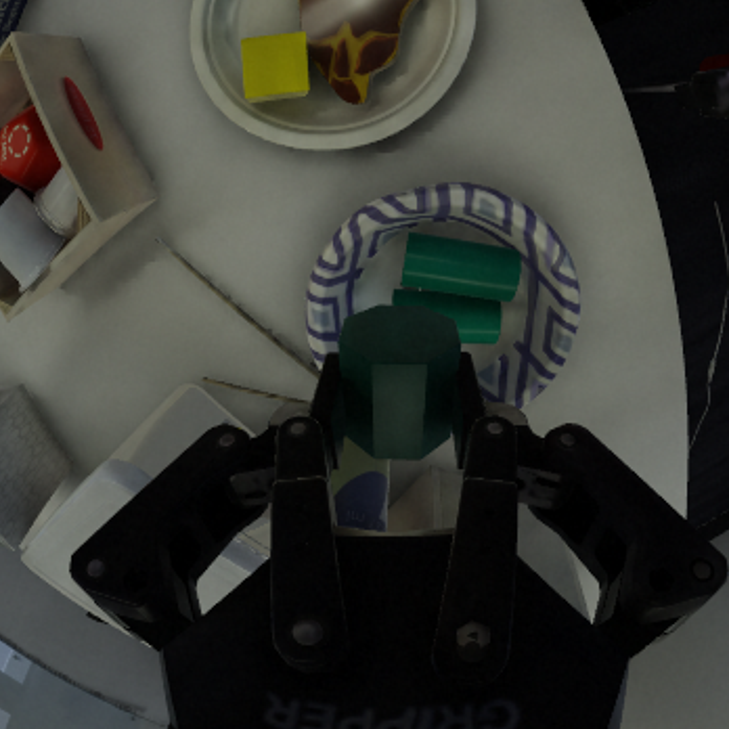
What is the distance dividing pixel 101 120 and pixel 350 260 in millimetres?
174

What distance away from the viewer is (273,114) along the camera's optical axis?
7.20 inches

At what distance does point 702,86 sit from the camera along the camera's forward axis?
100 millimetres

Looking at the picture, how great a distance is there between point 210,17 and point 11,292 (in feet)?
0.72

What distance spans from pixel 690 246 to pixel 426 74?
1.15 m

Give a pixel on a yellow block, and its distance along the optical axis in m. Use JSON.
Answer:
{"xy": [264, 72], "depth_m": 0.150}

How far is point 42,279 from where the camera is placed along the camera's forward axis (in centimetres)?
19.3

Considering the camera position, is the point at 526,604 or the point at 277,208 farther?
the point at 277,208

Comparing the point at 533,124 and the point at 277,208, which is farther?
the point at 277,208

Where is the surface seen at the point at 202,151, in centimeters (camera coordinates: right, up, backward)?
(-9.7, 11.9, -20.7)

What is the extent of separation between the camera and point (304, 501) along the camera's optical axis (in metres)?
0.08

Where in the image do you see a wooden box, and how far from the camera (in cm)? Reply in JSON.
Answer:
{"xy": [82, 153], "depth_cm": 16.5}

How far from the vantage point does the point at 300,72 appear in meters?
0.15

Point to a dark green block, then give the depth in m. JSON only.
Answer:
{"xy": [411, 417], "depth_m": 0.128}

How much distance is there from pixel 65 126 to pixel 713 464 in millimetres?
2147

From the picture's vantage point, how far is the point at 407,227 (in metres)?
0.21

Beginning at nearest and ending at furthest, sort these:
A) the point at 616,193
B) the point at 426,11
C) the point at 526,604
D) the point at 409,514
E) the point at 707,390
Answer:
the point at 526,604
the point at 426,11
the point at 616,193
the point at 409,514
the point at 707,390

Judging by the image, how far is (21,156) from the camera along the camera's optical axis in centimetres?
16.6

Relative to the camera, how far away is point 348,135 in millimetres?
182

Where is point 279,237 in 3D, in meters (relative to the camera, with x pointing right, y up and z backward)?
(-0.050, 0.073, -0.232)
